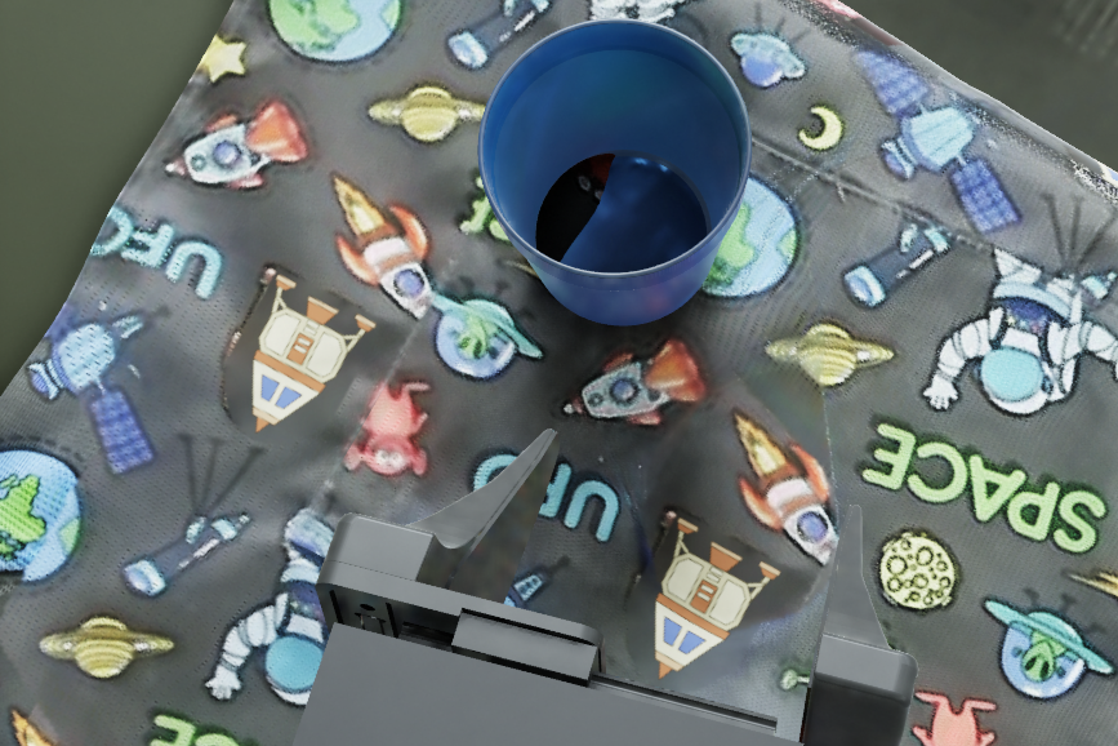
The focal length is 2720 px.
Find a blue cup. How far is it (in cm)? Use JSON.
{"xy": [646, 115], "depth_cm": 79.9}
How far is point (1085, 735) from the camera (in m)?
0.789
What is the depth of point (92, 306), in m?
0.819
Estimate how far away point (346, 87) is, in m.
0.832
